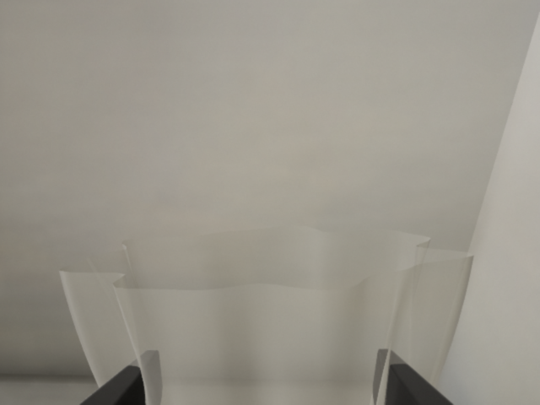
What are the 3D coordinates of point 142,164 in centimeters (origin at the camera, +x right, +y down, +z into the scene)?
(-10.3, -3.1, 35.2)

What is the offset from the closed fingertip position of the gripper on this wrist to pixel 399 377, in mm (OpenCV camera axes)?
(27, -6, -21)

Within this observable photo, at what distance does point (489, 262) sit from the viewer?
1.143 feet

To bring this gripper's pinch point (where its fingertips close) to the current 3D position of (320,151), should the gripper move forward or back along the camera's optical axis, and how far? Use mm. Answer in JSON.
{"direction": "forward", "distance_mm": 231}

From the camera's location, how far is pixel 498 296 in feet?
1.11

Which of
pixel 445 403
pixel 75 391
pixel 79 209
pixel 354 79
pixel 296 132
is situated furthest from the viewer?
pixel 75 391

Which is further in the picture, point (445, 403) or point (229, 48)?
point (229, 48)

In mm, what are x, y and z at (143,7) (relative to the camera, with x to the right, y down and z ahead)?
(-85, -131, 292)

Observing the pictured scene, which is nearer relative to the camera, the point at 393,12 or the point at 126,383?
the point at 126,383

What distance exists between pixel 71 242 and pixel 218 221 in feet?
0.46

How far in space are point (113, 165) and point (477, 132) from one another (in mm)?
285

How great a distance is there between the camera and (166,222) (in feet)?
1.25

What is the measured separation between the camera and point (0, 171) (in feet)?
1.19

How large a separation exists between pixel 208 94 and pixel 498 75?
20.6 centimetres

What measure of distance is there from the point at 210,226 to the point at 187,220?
0.02 metres

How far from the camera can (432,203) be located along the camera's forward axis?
0.36 meters

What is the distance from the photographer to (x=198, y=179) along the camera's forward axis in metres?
0.36

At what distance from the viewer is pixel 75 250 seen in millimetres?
400

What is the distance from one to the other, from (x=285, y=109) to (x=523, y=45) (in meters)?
0.17

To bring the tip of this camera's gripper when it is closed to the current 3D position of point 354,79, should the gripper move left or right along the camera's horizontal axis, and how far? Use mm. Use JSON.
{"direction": "right", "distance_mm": 61}

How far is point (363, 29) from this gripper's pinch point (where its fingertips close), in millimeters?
251

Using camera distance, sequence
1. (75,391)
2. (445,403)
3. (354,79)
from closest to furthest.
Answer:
(445,403) → (354,79) → (75,391)

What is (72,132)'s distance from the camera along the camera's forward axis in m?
0.34

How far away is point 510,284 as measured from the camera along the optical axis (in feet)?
1.05

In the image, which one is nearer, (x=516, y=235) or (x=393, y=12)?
(x=393, y=12)

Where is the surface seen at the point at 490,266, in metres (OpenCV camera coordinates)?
(0.176, 0.051, 0.347)

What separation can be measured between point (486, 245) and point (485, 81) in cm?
13.1
